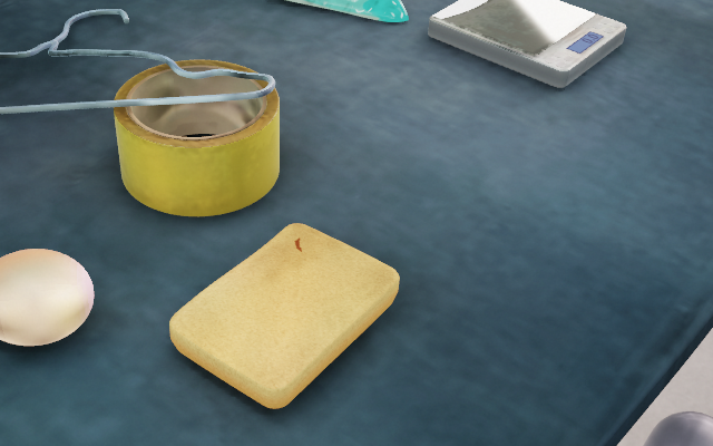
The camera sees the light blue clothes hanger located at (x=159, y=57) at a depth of 64.5 cm.
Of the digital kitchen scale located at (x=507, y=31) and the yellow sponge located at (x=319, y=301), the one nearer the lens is the yellow sponge.
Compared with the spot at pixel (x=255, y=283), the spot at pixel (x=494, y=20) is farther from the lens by 26.9 cm.
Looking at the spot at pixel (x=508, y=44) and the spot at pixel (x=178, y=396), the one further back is the spot at pixel (x=508, y=44).
